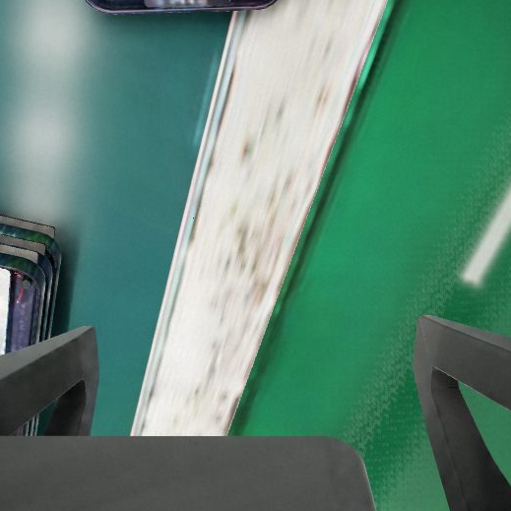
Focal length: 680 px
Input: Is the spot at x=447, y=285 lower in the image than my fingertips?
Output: No.
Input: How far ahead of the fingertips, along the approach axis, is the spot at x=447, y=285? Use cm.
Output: That'd be 8.4cm.
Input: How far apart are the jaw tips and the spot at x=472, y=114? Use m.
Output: 0.107m from the fingertips.
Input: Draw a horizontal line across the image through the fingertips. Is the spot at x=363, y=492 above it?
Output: No.
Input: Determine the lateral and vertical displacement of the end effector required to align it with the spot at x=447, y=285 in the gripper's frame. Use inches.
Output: It's 2.9in to the right and 1.0in down in the gripper's frame.
